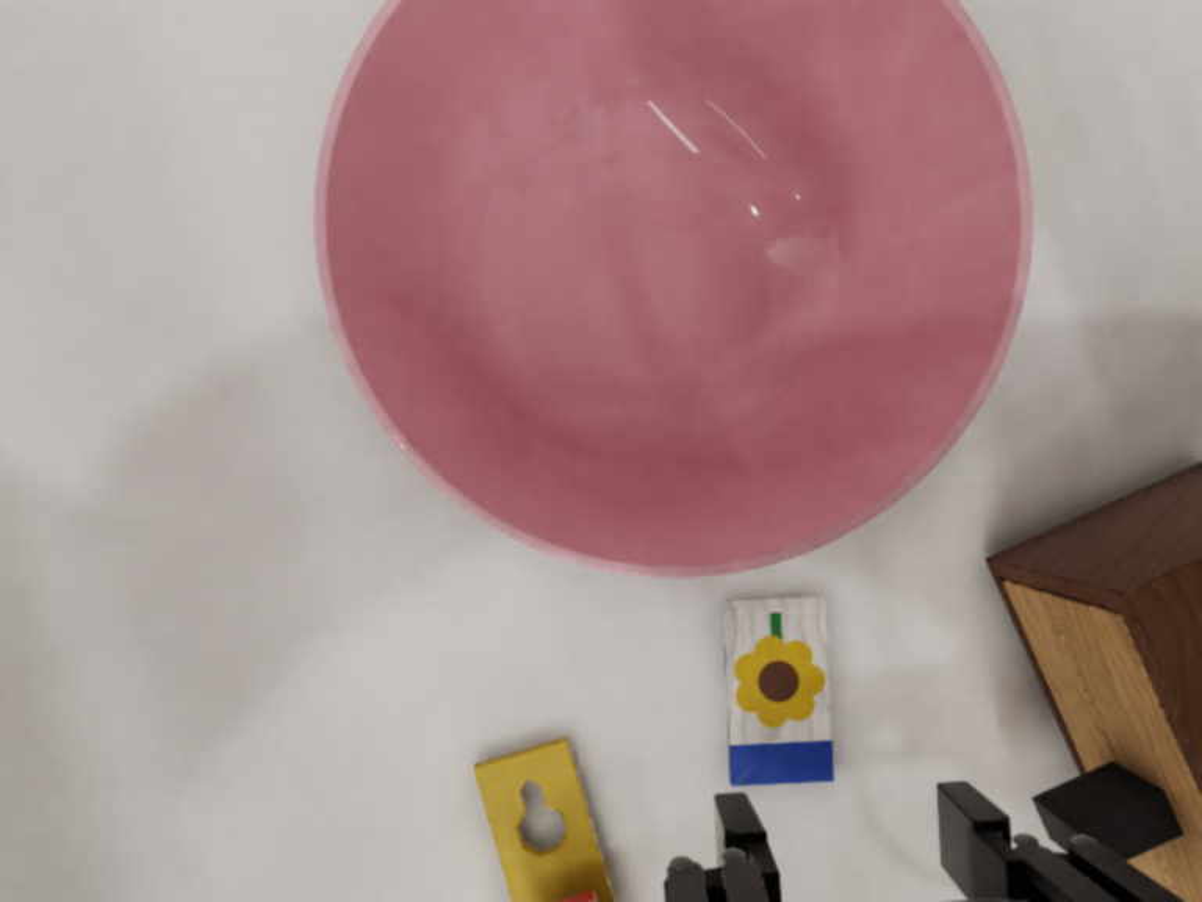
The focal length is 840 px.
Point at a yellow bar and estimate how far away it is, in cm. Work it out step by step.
Location: (496, 779)
Edges: (496, 846), (591, 818)
Apparent span = √((591 − 496)² + (846 − 818)²) = 99 px
True span ≈ 2.9 cm
Distance from the camera = focal length × true span / apparent span = 840 × 2.9 / 99 = 24.6 cm
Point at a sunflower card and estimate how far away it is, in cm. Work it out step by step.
Location: (795, 671)
Edges: (773, 596), (782, 784)
Apparent span = √((782 − 773)² + (784 − 596)²) = 188 px
True span ≈ 5.4 cm
Distance from the camera = focal length × true span / apparent span = 840 × 5.4 / 188 = 24.1 cm
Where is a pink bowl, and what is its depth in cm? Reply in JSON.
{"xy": [775, 342], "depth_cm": 23.7}
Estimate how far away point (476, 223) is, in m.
0.229
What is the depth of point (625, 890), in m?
0.246
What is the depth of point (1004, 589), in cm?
24.3
